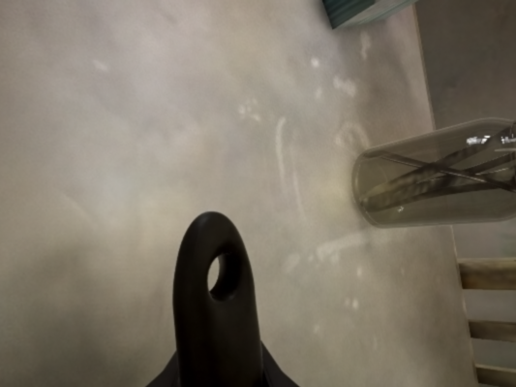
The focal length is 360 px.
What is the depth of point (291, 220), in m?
0.280
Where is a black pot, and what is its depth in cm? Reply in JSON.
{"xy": [211, 352], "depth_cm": 11.7}
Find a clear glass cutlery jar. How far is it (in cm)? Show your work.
Pixel: (384, 175)
Edge pixels: (438, 130), (445, 225)
Apparent size = sqrt((445 - 438)^2 + (225 - 130)^2) = 95 px
True size ≈ 7.5 cm
Depth = focal length * true size / apparent size = 360 * 7.5 / 95 = 28.4 cm
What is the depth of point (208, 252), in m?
0.117
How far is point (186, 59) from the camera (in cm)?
24.4
